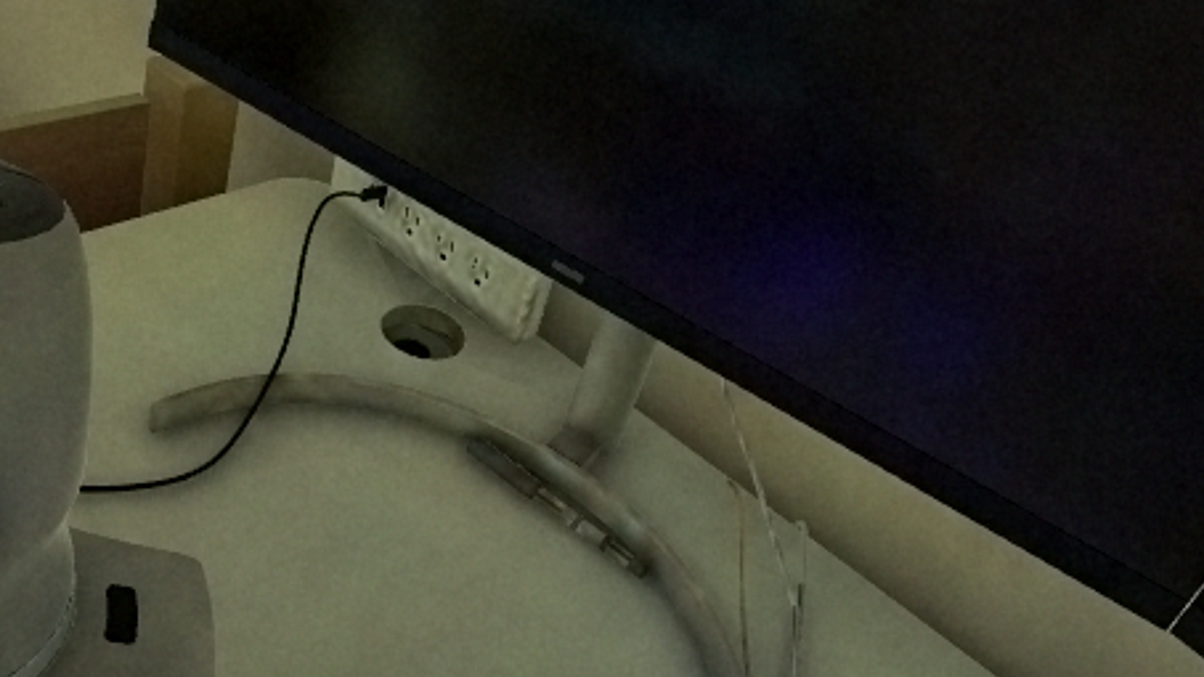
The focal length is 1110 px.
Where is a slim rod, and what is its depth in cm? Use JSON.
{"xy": [537, 489], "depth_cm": 70.4}
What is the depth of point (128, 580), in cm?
34.5
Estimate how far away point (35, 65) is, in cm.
133.5
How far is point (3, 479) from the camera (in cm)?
25.4
